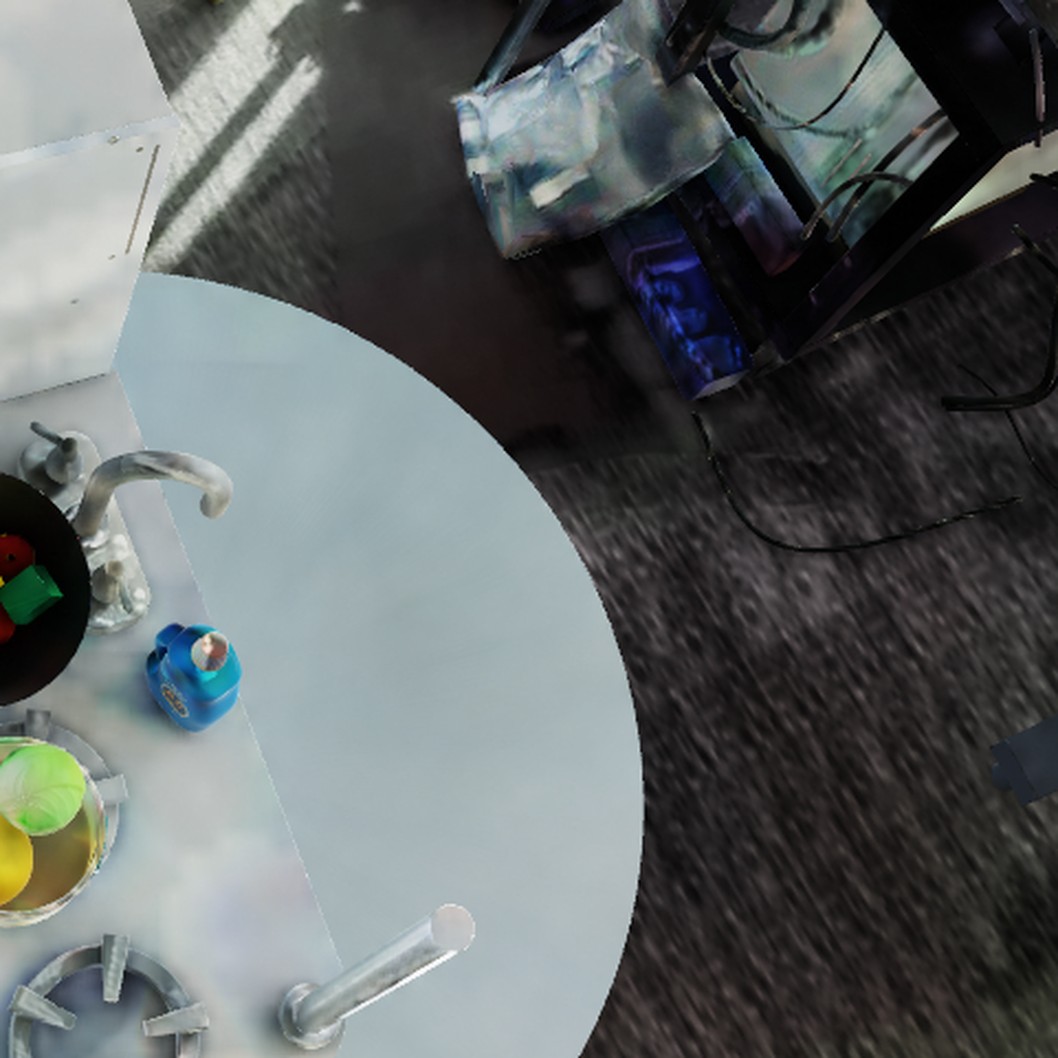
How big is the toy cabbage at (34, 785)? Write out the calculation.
True span ~ 6.1 cm
Opposite edges: (0, 764), (77, 811)
Span in the image = sqrt((77 - 0)**2 + (811 - 764)**2) = 90 px
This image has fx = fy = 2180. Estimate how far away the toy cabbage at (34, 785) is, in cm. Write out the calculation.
Depth = focal length * true span / span in the image = 2180 * 6.1 / 90 = 147.8 cm
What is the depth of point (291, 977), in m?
1.55
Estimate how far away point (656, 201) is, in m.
3.10
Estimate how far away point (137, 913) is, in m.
1.55
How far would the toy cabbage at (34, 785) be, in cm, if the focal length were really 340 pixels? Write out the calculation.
Depth = focal length * true span / span in the image = 340 * 6.1 / 90 = 23.0 cm
